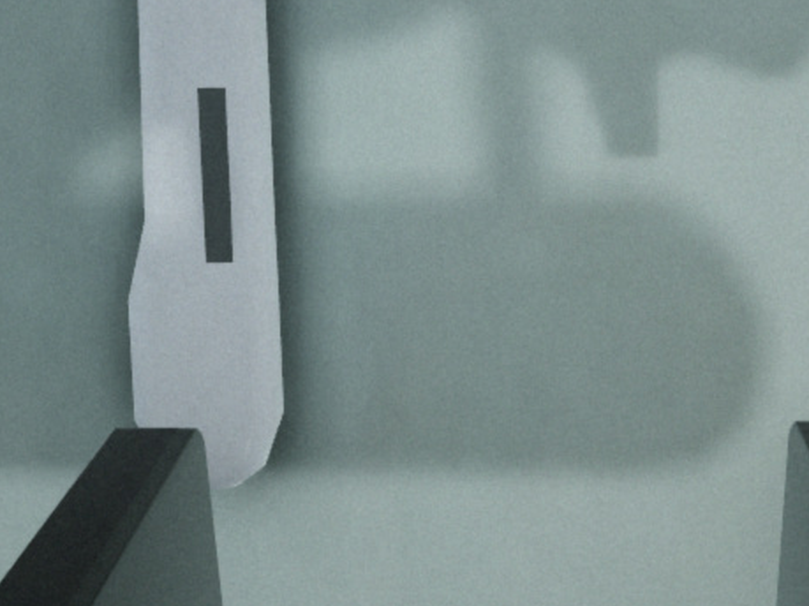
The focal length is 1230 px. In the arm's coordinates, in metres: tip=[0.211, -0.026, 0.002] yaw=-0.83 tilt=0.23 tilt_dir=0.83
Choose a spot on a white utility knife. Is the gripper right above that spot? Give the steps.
White utility knife: at (185, 51)
Going straight down, the gripper lands at: (516, 388)
Error right in the image: about -0.044 m
Error up in the image: about 0.047 m
Image right, in the arm's axes = (cos(yaw), sin(yaw)) = (cos(-0.83), sin(-0.83)) = (0.675, -0.738)
Image up, in the arm's axes = (-sin(yaw), cos(yaw)) = (0.738, 0.675)
Move = error right * image right + error up * image up = -0.044 * (0.675, -0.738) + 0.047 * (0.738, 0.675) = (0.005, 0.064) m
New position = tip + move = (0.211, -0.026) + (0.005, 0.064) = (0.216, 0.038) m
Length of the move = sqrt(0.005^2 + 0.064^2) = 0.064 m
Lined up (within 0.02 m)? 0.064 >= 0.02, so no
